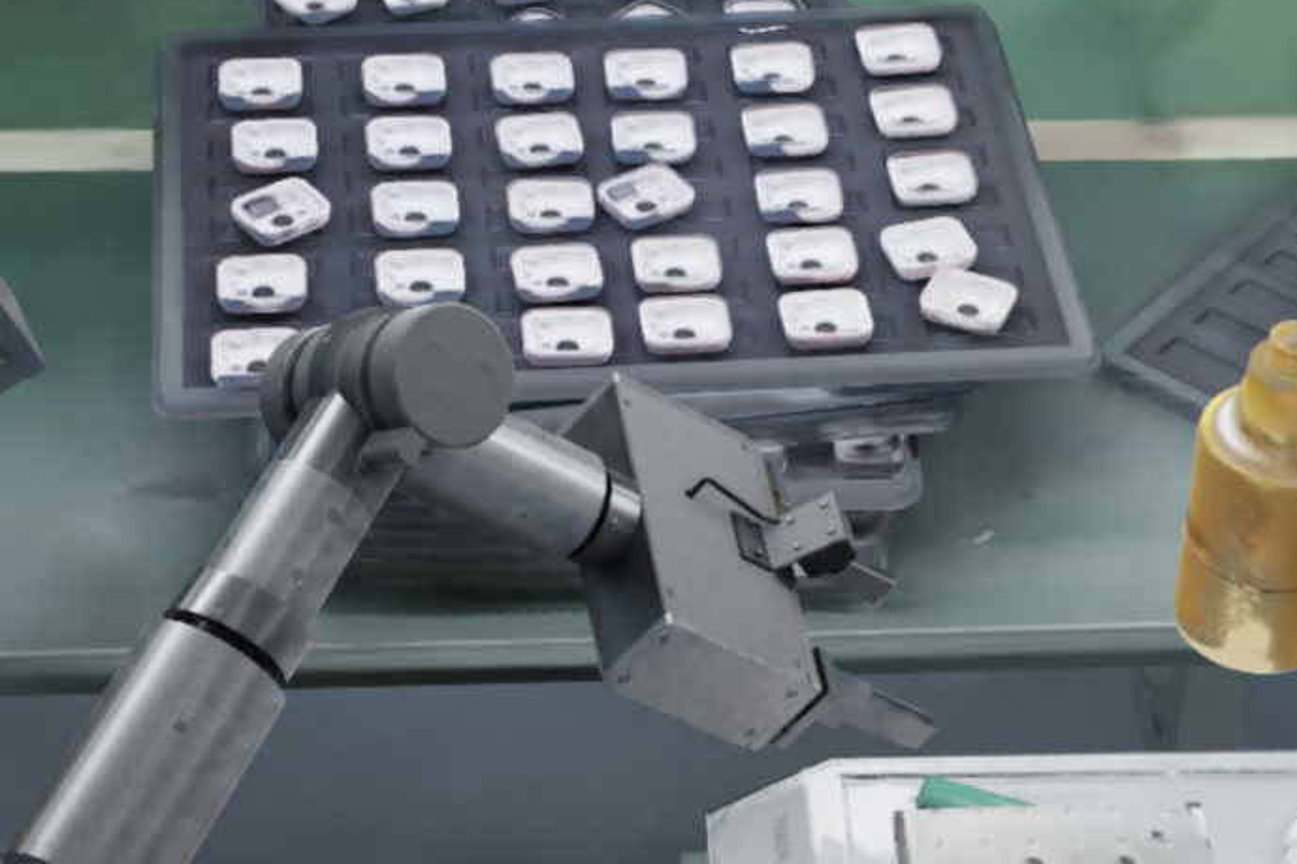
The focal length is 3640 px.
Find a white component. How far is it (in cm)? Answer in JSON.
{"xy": [962, 292], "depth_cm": 178.5}
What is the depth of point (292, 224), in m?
1.795
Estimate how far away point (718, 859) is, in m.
1.652
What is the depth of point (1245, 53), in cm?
215.6
